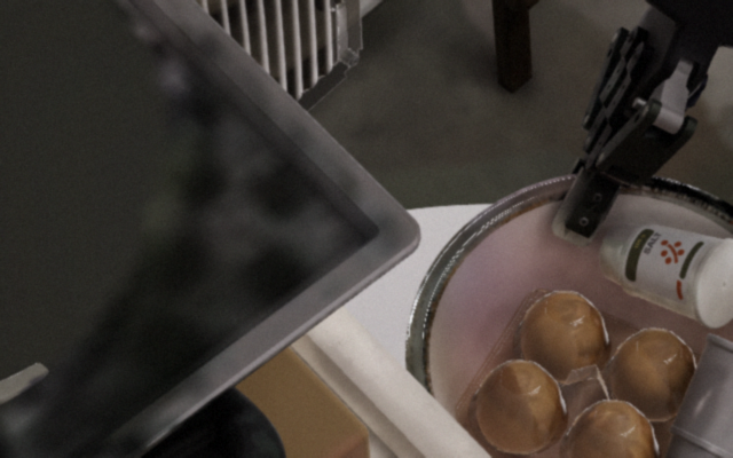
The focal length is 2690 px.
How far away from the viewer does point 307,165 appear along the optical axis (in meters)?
0.771

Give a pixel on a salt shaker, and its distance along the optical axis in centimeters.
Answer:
(660,258), 130.5 centimeters

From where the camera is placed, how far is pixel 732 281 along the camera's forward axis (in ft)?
4.292

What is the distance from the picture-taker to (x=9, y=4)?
809mm

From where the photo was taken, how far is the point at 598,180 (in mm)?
1318

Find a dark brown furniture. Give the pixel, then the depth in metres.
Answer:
(505,24), 2.898 metres

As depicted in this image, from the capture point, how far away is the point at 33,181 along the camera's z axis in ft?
2.542

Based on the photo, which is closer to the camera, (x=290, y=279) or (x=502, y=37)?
(x=290, y=279)

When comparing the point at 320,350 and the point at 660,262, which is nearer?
the point at 320,350

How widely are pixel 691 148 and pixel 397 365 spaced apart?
1943mm

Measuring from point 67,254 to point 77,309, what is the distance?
0.019 meters

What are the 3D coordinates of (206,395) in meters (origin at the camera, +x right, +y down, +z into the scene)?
(-0.043, 0.045, 0.727)

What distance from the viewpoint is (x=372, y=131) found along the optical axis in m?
2.978

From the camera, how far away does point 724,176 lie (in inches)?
115.39

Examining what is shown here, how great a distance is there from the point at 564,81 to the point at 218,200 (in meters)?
2.255

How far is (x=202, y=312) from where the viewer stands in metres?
0.749

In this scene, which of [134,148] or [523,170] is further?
[523,170]

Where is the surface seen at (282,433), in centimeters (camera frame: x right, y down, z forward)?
(-2.7, 6.5, 86.0)

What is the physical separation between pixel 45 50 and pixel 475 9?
7.479ft
